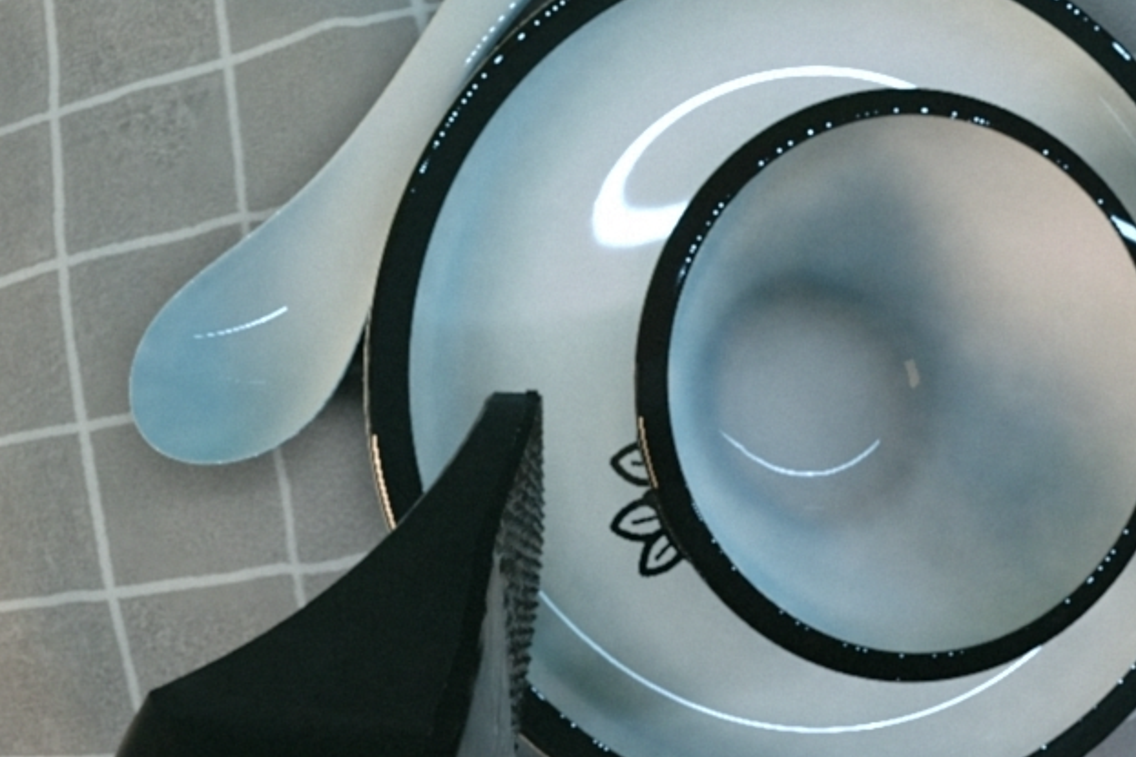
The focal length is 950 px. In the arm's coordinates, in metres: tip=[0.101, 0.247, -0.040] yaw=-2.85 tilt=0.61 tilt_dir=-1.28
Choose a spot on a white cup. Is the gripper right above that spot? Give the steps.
White cup: at (872, 404)
Spot straight below the gripper: (815, 444)
Offset right in the picture ≈ 0.012 m
Offset up in the picture ≈ 0.008 m
Picture right, in the arm's axes = (cos(yaw), sin(yaw)) = (cos(-2.85), sin(-2.85)) = (-0.958, -0.287)
Picture up, in the arm's axes = (-sin(yaw), cos(yaw)) = (0.287, -0.958)
Move = offset right × picture right + offset up × picture up = 0.012 × (-0.958, -0.287) + 0.008 × (0.287, -0.958) = (-0.009, -0.011) m
New position = tip + move = (0.101, 0.247) + (-0.009, -0.011) = (0.092, 0.236) m
Length of the move = √((-0.009)² + (-0.011)²) = 0.014 m
Lined up (within 0.02 m)? 0.014 < 0.02, so yes
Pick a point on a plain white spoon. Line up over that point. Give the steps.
Plain white spoon: at (285, 316)
Spot straight below the gripper: (815, 444)
Offset right in the picture ≈ -0.107 m
Offset up in the picture ≈ 0.027 m
Picture right, in the arm's axes = (cos(yaw), sin(yaw)) = (cos(-2.85), sin(-2.85)) = (-0.958, -0.287)
Picture up, in the arm's axes = (-sin(yaw), cos(yaw)) = (0.287, -0.958)
Move = offset right × picture right + offset up × picture up = -0.107 × (-0.958, -0.287) + 0.027 × (0.287, -0.958) = (0.110, 0.005) m
New position = tip + move = (0.101, 0.247) + (0.110, 0.005) = (0.211, 0.252) m
Length of the move = √(0.110² + 0.005²) = 0.110 m
Already lined up (within 0.02 m)? 0.110 ≥ 0.02, so no
